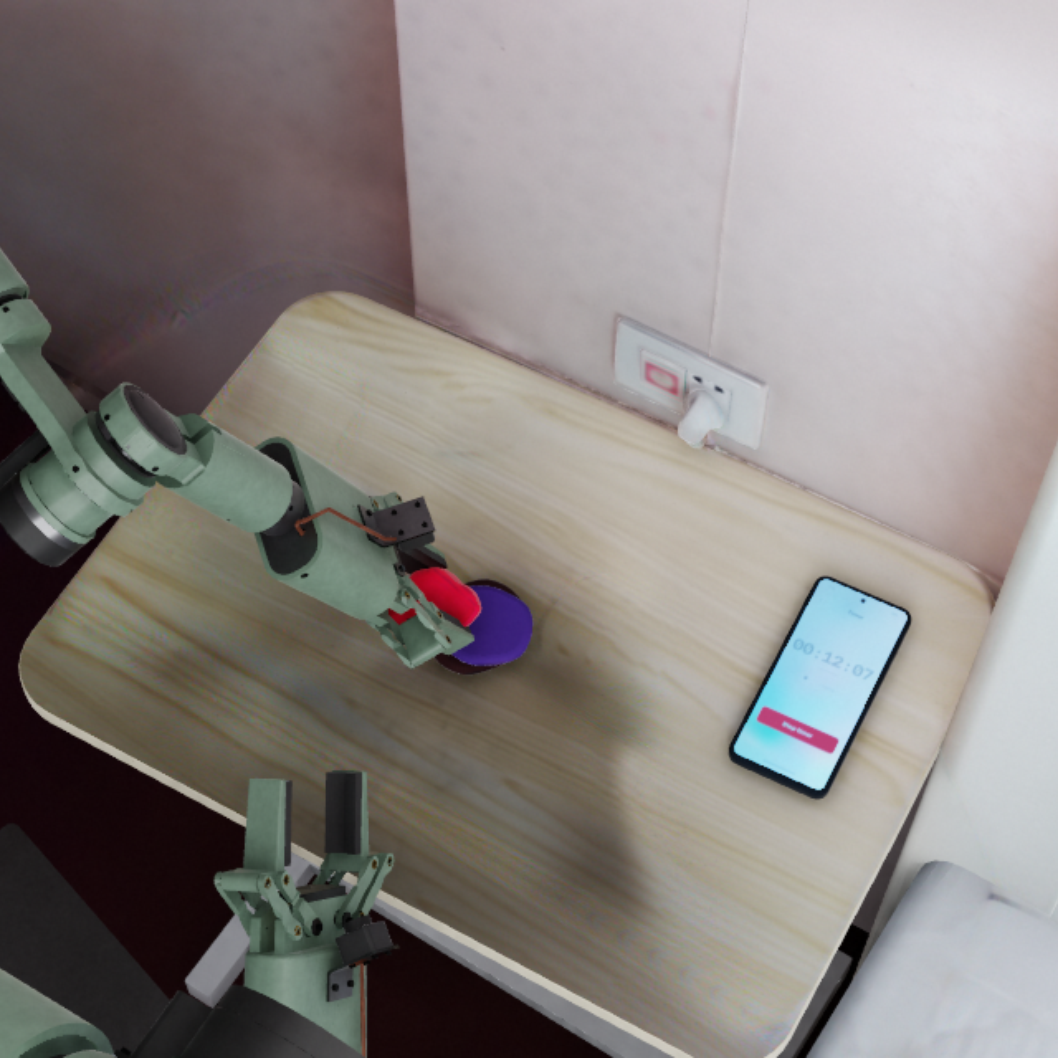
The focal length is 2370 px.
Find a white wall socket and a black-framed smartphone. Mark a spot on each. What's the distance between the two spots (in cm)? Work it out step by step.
White wall socket: at (653, 366), depth: about 171.8 cm
Black-framed smartphone: at (815, 676), depth: about 165.8 cm
Difference in the image plane: about 24.8 cm
Depth difference = 171.8 - 165.8 = 6.0 cm
Distance = sqrt(difference in the image plane^2 + depth difference^2) = sqrt(24.8^2 + 6.0^2) = 25.5 cm
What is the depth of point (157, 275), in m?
2.28
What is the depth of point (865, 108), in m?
1.43
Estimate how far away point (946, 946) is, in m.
1.68
